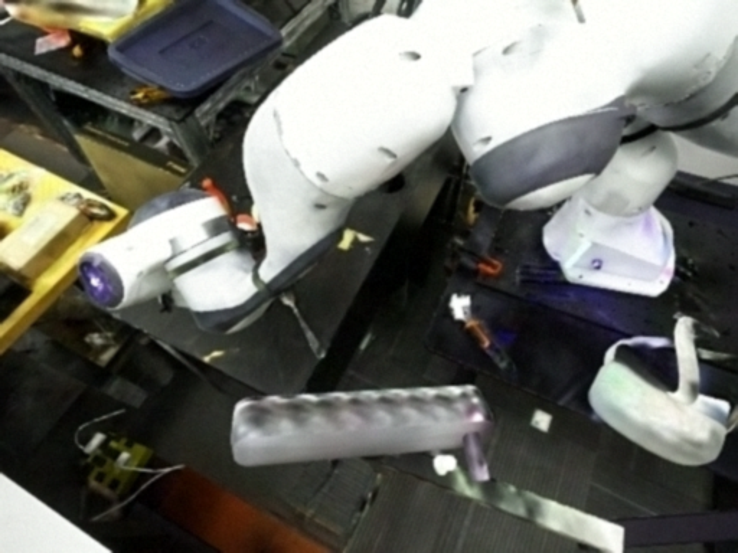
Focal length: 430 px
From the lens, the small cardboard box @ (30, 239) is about 33.5 inches away.
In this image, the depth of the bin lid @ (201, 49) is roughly 41.7 inches.
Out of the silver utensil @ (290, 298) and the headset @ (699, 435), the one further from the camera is the silver utensil.
